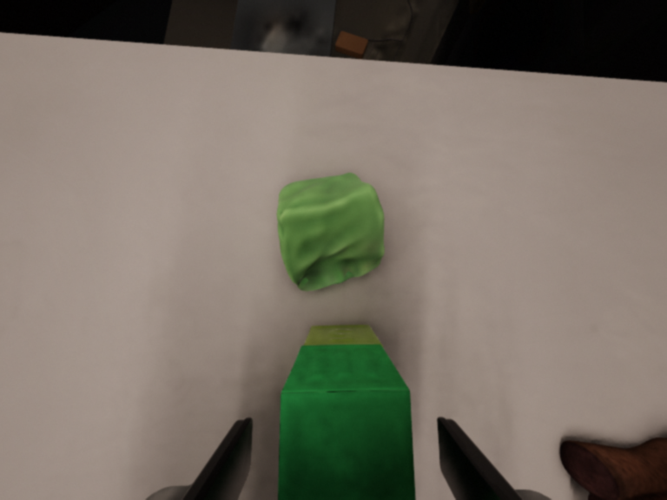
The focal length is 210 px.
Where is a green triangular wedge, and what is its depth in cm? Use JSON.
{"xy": [313, 238], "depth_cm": 16.0}
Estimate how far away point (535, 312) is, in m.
0.194
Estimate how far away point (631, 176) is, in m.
0.209
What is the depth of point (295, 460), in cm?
8.2
